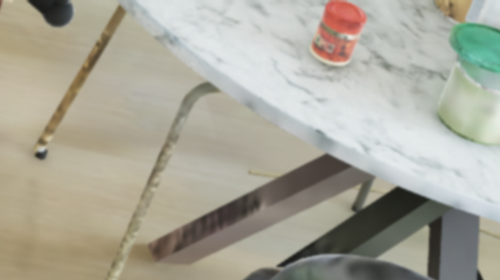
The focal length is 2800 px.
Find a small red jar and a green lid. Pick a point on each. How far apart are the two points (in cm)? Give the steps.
Small red jar: pixel (326, 40), depth ≈ 282.2 cm
Green lid: pixel (478, 36), depth ≈ 283.0 cm
Offset in the image plane ≈ 15.5 cm
Depth offset = 283.0 − 282.2 = 0.8 cm
Straight-line distance = √(offset in the image plane² + depth offset²) = √(15.5² + 0.8²) = 15.5 cm
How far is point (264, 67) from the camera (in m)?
2.79
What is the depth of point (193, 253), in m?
3.75
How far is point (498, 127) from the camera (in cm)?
278.3
